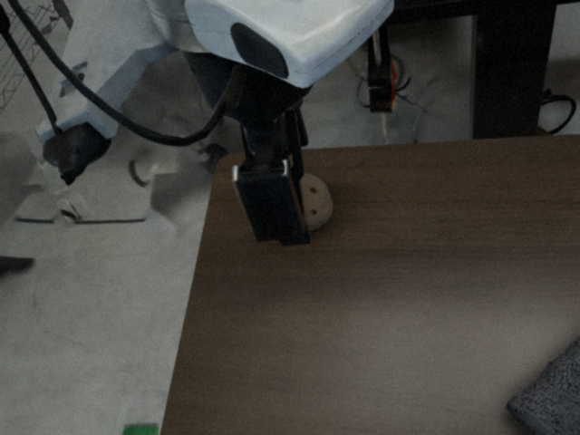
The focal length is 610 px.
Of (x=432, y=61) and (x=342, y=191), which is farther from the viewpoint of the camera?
(x=432, y=61)

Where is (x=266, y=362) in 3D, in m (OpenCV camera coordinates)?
(-0.017, 0.104, 0.443)

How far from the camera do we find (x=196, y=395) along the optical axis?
440 mm

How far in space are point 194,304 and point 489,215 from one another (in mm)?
240

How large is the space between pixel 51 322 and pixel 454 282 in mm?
1141

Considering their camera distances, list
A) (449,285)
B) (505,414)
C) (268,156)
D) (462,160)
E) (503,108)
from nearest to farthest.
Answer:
(268,156), (505,414), (449,285), (462,160), (503,108)

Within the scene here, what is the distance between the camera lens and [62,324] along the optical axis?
4.453ft

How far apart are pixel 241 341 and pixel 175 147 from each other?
1199mm

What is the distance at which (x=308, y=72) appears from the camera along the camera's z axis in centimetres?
26.6

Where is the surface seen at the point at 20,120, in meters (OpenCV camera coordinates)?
(-0.784, -0.281, 1.787)

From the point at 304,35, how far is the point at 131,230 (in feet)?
4.161

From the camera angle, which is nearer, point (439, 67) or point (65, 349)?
point (65, 349)

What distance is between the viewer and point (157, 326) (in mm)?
1304

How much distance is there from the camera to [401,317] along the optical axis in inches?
17.40

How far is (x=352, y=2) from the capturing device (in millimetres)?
271

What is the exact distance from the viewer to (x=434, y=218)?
483 mm

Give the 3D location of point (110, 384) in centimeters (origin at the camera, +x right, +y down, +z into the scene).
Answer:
(-36.6, 34.0, 125.1)

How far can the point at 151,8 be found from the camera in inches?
11.92

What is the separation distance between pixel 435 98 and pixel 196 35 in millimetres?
1287

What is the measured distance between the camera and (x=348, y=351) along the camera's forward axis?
0.436 m

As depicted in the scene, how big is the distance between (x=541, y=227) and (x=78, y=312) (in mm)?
1140

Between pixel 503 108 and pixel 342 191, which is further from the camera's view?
pixel 503 108

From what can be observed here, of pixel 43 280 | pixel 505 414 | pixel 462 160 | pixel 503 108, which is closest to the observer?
pixel 505 414
